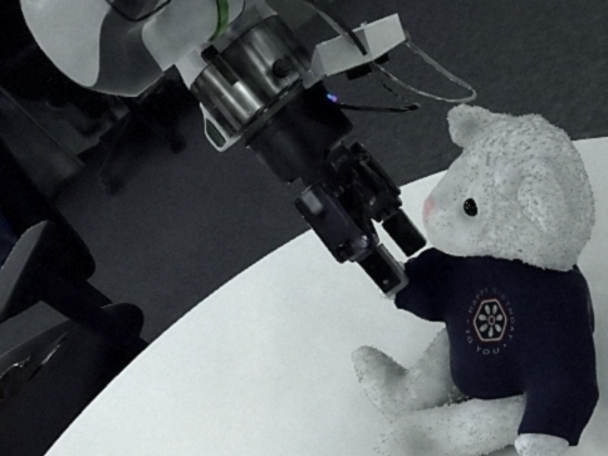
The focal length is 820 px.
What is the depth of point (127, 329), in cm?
157.1
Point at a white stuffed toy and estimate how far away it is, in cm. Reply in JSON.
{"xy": [510, 314], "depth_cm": 58.2}
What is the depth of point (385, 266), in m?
0.613
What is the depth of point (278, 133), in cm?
60.4
